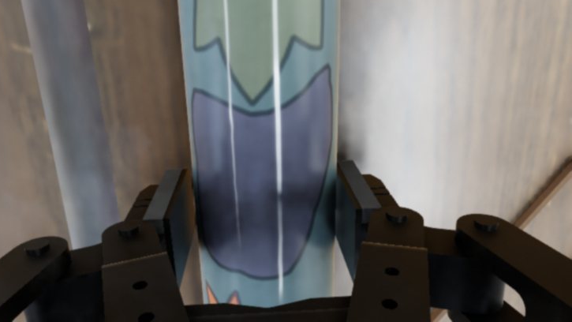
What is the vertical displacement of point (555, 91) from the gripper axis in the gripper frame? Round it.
Up 3 cm
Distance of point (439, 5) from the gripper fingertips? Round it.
~8 cm
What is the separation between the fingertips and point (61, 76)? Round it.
~7 cm
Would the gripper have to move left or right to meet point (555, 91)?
Right
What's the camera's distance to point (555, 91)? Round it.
~16 cm
